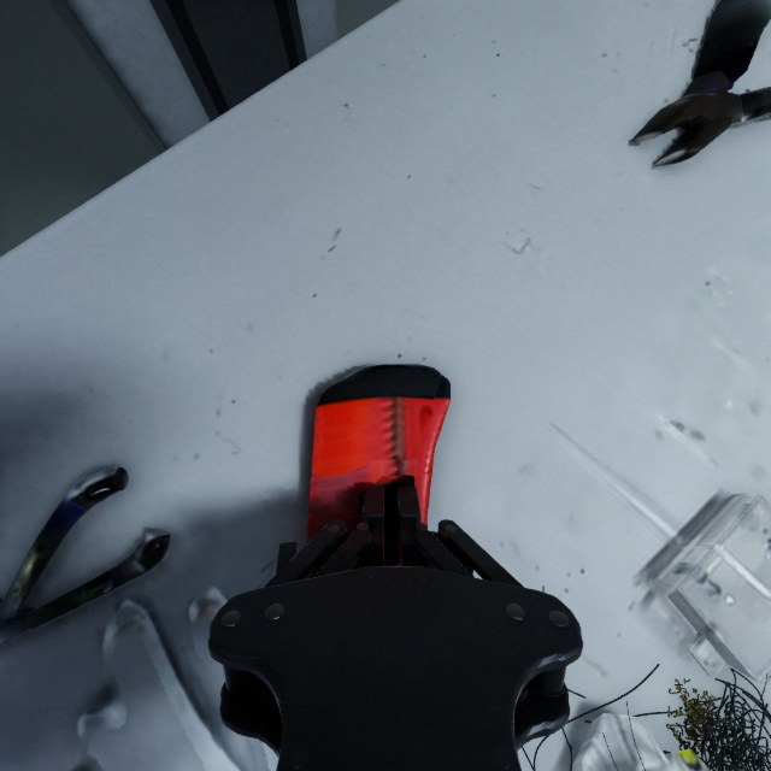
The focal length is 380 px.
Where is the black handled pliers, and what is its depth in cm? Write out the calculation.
Position in the image: (723, 51)
Endpoints: (695, 72), (765, 116)
Apparent size = √((765 - 695)² + (116 - 72)²) = 83 px
Actual size ≈ 5.0 cm
Depth = focal length × actual size / apparent size = 380 × 5.0 / 83 = 22.9 cm
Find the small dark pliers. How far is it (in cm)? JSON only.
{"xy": [65, 516], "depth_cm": 17.1}
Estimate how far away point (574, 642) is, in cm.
8.7
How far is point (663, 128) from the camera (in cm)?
21.6
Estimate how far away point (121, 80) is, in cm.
27.1
